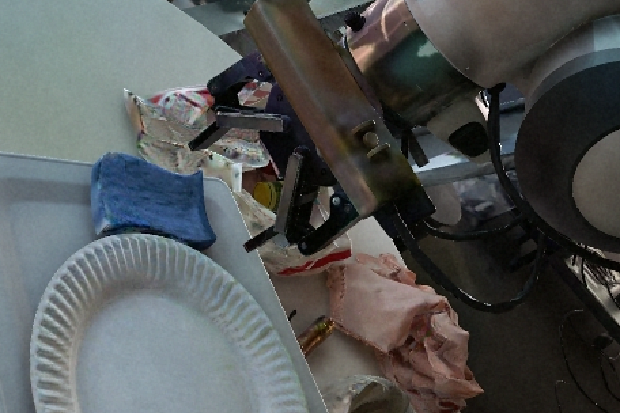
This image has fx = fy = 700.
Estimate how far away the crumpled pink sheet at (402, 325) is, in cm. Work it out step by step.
Physical span ≈ 22.4 cm
Edge pixels: (343, 263), (471, 396)
Span in the image = √((471 - 343)² + (396 - 263)²) = 185 px
Depth = focal length × physical span / span in the image = 700 × 22.4 / 185 = 84.8 cm
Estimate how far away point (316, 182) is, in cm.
49.5
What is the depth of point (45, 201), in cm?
48.7
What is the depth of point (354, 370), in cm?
86.8
